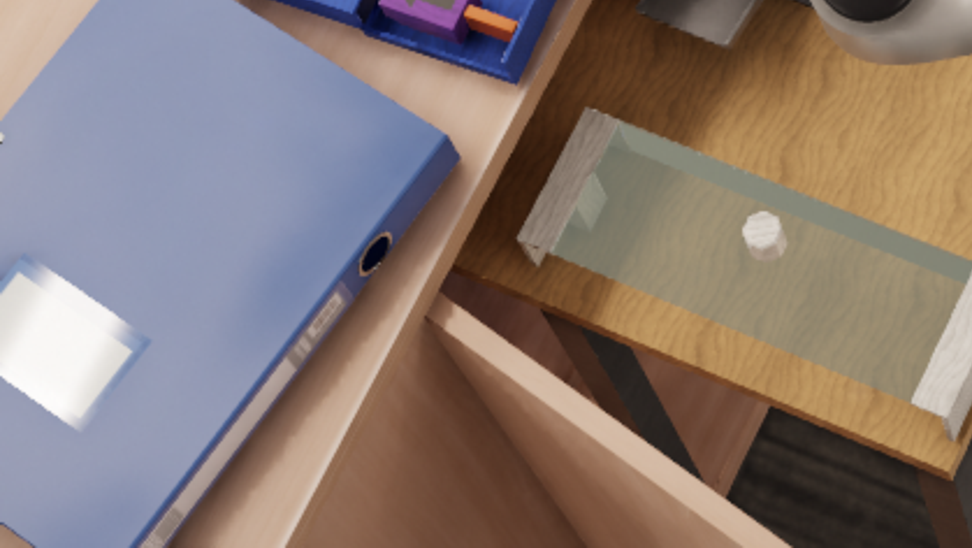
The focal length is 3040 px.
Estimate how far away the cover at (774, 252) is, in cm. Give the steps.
Physical size ≈ 9.0 cm
Opposite edges: (742, 331), (800, 192)
Size in pixels = √((800 - 742)² + (331 - 192)²) = 151 px
Depth = focal length · physical size / size in pixels = 3040 · 9.0 / 151 = 181.2 cm
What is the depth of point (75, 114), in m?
1.763
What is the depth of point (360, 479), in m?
1.746
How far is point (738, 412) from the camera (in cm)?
255.6
